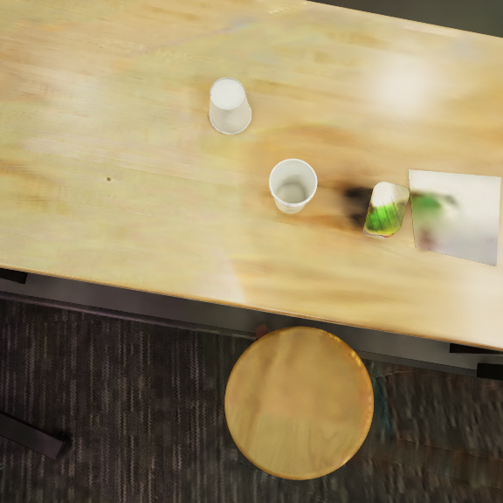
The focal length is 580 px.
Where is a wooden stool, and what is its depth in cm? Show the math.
Pixel: (315, 423)
Endpoints: (284, 478), (314, 327)
Size in the image = sqrt((314 - 284)**2 + (478 - 327)**2) = 154 px
Physical size ~ 32.8 cm
Depth = focal length * physical size / size in the image = 580 * 32.8 / 154 = 123.5 cm
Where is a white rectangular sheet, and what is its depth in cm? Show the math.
Pixel: (465, 223)
Endpoints: (412, 214), (498, 221)
Size in the image = sqrt((498 - 412)**2 + (221 - 214)**2) = 86 px
Physical size ~ 15.9 cm
Depth = focal length * physical size / size in the image = 580 * 15.9 / 86 = 107.2 cm
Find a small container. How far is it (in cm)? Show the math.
Pixel: (395, 196)
Endpoints: (380, 235), (393, 183)
Size in the image = sqrt((393 - 380)**2 + (235 - 183)**2) = 54 px
Physical size ~ 9.0 cm
Depth = focal length * physical size / size in the image = 580 * 9.0 / 54 = 96.7 cm
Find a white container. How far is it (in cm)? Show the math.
Pixel: (293, 187)
Endpoints: (274, 166), (309, 201)
Size in the image = sqrt((309 - 274)**2 + (201 - 166)**2) = 49 px
Physical size ~ 7.9 cm
Depth = focal length * physical size / size in the image = 580 * 7.9 / 49 = 93.5 cm
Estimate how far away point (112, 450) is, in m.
1.844
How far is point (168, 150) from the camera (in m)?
1.043
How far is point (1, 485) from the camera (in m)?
1.807
